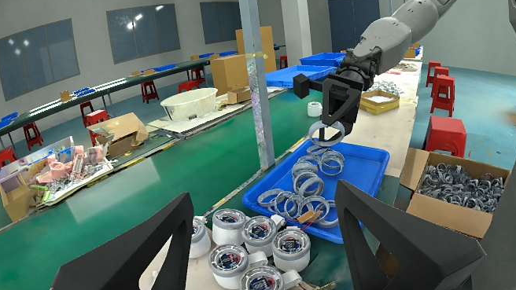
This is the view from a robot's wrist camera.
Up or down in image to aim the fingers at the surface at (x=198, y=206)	down
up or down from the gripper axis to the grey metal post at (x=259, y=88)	down
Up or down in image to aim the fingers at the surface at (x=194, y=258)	down
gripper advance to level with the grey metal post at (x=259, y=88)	422 mm
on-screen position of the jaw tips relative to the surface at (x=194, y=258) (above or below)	above
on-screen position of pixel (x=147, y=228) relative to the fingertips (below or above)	below
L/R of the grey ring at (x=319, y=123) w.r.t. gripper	right
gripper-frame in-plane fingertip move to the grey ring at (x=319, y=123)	right: 95 mm, then down: 74 mm
